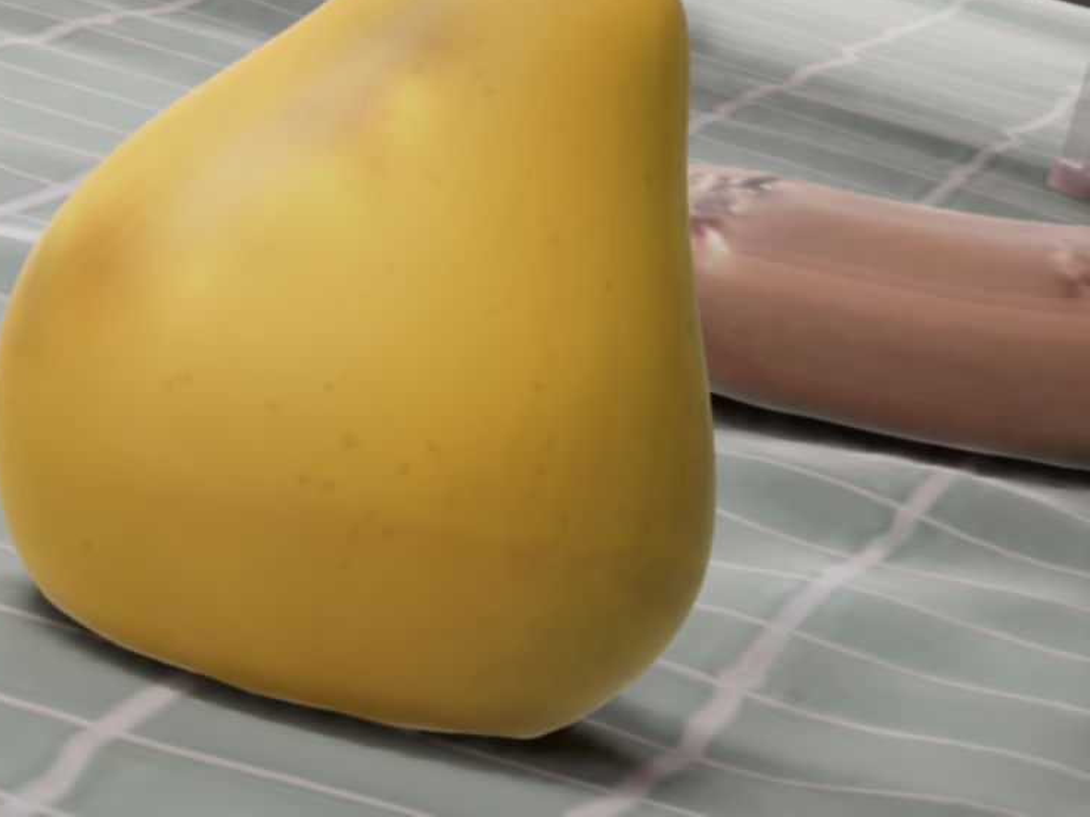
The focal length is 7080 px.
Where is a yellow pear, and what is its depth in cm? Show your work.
Pixel: (387, 325)
Endpoints: (11, 293), (695, 284)
Apparent span = sqrt((695 - 11)^2 + (293 - 284)^2) = 684 px
Actual span ≈ 7.2 cm
Distance = focal length * actual span / apparent span = 7080 * 7.2 / 684 = 74.5 cm
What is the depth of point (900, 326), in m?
1.021
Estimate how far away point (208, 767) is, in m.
0.705
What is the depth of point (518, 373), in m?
0.731
